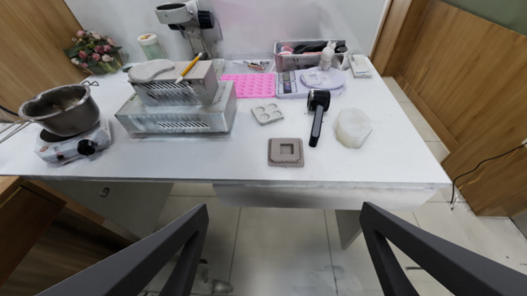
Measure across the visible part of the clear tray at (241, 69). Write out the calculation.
Actual span ≈ 19.2 cm
Edges: (221, 64), (274, 62)
Span in pixels = √((274 − 221)² + (64 − 62)²) = 53 px
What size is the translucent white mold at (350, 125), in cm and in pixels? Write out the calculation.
Actual span ≈ 8.1 cm
Edges: (337, 118), (368, 136)
Span in pixels = √((368 − 337)² + (136 − 118)²) = 36 px
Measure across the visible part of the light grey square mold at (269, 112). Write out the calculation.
Actual span ≈ 7.4 cm
Edges: (254, 117), (279, 110)
Span in pixels = √((279 − 254)² + (117 − 110)²) = 26 px
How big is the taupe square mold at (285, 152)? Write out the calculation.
Actual span ≈ 8.0 cm
Edges: (267, 152), (303, 152)
Span in pixels = 303 − 267 = 36 px
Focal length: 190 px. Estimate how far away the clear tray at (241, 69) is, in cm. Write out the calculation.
Depth = focal length × actual span / span in pixels = 190 × 19.2 / 53 = 68.8 cm
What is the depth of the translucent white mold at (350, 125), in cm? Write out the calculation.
Depth = focal length × actual span / span in pixels = 190 × 8.1 / 36 = 42.8 cm
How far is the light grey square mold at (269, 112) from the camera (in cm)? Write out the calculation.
Depth = focal length × actual span / span in pixels = 190 × 7.4 / 26 = 54.1 cm
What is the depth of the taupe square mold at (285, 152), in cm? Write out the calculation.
Depth = focal length × actual span / span in pixels = 190 × 8.0 / 36 = 42.2 cm
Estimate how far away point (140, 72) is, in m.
0.412
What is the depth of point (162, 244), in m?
0.070
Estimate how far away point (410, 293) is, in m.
0.081
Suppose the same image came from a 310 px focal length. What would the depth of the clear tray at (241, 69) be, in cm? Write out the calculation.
Depth = focal length × actual span / span in pixels = 310 × 19.2 / 53 = 112.3 cm
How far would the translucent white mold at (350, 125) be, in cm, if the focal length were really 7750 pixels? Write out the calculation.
Depth = focal length × actual span / span in pixels = 7750 × 8.1 / 36 = 1743.8 cm
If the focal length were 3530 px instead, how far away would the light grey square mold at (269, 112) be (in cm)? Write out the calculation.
Depth = focal length × actual span / span in pixels = 3530 × 7.4 / 26 = 1004.7 cm
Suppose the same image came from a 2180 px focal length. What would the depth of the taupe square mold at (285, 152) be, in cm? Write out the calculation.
Depth = focal length × actual span / span in pixels = 2180 × 8.0 / 36 = 484.4 cm
